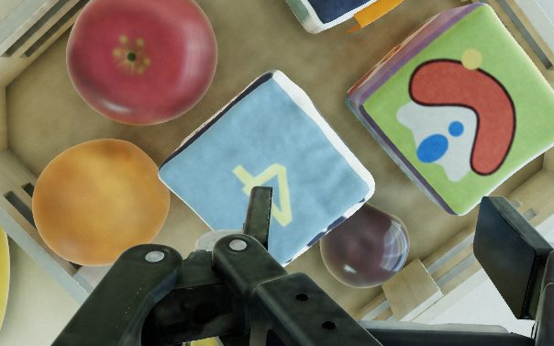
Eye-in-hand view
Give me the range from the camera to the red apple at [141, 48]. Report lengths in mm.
Approximately 242 mm
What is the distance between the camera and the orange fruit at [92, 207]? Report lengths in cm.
Approximately 25.8 cm
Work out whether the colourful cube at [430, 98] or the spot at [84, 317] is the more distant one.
The colourful cube at [430, 98]
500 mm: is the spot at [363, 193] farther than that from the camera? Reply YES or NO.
NO
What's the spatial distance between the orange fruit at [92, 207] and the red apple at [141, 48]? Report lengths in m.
Approximately 0.085 m
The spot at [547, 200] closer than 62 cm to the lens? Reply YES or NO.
YES
